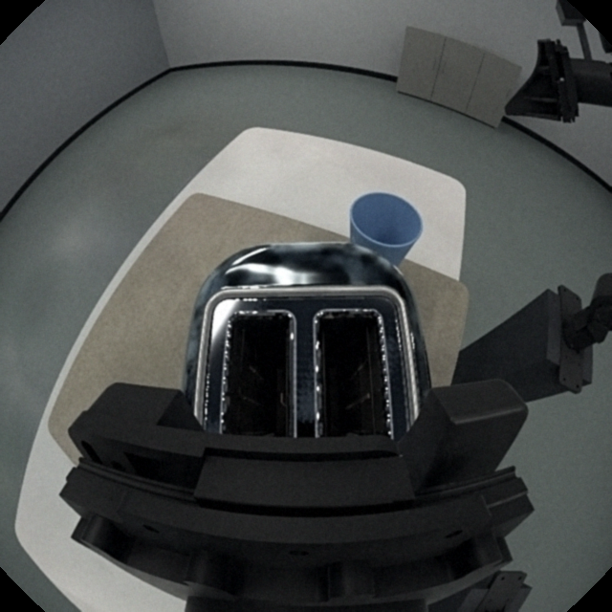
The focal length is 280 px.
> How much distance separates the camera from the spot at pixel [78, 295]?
~129.4 cm
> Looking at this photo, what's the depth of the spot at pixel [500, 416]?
~3.9 cm
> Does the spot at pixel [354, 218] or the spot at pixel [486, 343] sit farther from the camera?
the spot at pixel [486, 343]
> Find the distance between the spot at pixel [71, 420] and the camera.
~28.3 cm
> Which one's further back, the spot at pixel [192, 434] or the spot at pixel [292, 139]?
the spot at pixel [292, 139]
